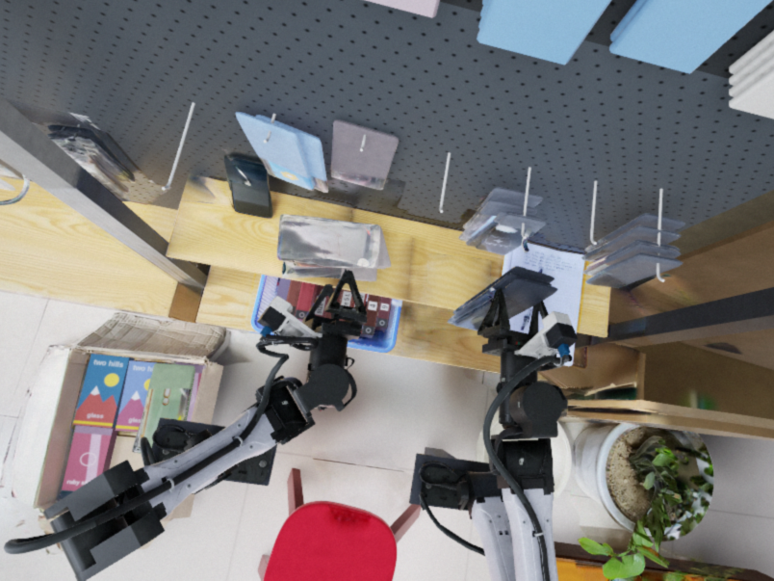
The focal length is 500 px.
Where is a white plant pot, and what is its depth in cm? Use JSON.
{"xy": [637, 474], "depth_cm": 129.0}
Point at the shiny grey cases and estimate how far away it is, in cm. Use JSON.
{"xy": [317, 248], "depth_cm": 95.8}
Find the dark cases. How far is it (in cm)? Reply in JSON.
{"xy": [471, 315], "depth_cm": 87.0}
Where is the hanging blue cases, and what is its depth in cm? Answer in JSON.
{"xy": [303, 153], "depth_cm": 79.2}
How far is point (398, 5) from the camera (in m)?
0.44
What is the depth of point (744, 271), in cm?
97.0
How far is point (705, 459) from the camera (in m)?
1.31
